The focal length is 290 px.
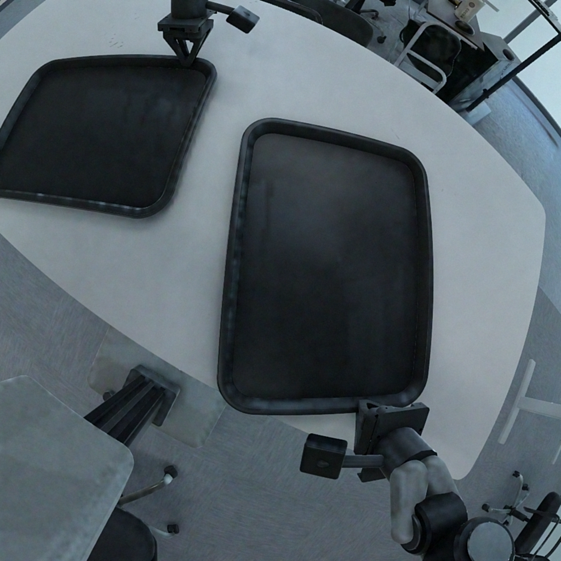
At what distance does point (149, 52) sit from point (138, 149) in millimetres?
242

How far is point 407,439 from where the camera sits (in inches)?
9.50

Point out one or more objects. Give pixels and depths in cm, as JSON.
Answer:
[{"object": "black tray", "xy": [144, 105], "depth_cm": 36.9}]

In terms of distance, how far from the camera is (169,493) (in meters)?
0.949

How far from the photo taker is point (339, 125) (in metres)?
0.429

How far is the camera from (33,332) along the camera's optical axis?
0.914m

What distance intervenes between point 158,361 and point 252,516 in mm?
879

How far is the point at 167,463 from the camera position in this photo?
0.969 meters

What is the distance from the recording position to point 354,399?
14.49 inches

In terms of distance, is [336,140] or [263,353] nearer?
[263,353]

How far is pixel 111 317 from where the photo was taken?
0.339 m

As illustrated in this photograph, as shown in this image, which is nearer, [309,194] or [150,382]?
[309,194]

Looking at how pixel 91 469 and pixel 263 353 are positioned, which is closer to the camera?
pixel 91 469

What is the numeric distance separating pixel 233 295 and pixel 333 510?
1348 millimetres

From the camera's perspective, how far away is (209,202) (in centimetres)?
37.8

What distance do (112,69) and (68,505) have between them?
24.39 inches

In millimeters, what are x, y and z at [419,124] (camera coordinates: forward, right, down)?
(465, 276, -310)

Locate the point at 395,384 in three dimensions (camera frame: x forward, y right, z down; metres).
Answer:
(0.387, 0.173, 0.156)
